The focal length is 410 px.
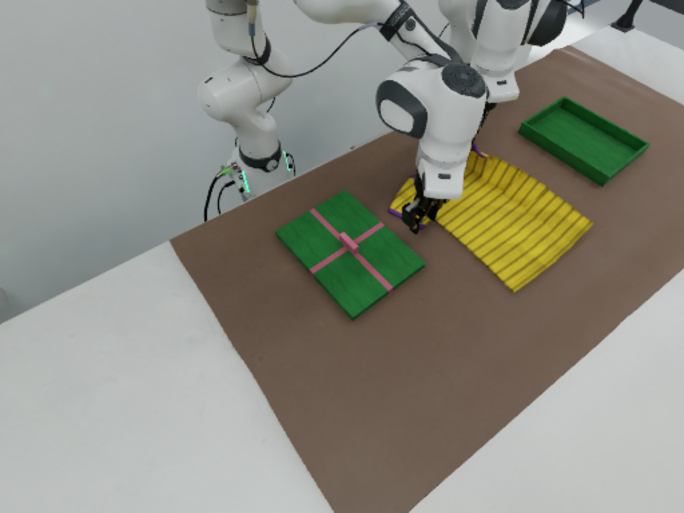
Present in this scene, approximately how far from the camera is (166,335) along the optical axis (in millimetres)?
885

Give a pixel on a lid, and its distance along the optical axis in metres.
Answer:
[330, 230], 1.020 metres

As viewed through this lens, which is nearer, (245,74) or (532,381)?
(532,381)

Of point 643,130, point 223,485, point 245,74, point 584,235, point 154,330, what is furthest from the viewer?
point 643,130

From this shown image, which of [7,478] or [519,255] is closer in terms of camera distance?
[7,478]

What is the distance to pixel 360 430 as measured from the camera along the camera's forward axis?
30.58 inches

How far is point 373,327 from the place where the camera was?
89.5cm

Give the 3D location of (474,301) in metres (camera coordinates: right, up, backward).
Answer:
(0.306, -0.103, -0.933)

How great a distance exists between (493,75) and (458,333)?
0.551m

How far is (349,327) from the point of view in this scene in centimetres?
89.5

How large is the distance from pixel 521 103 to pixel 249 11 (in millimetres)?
1000

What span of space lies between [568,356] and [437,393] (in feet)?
0.970

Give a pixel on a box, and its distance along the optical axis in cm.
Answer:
(559,122), 128.4 cm

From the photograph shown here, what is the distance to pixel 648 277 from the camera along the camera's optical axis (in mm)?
963

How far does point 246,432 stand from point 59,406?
0.379m

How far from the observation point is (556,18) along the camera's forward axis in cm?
81.0

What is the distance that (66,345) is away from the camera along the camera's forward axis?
87.2 centimetres

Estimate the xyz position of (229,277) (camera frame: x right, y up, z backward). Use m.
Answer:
(-0.269, -0.049, -0.966)

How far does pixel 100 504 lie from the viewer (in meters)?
0.710
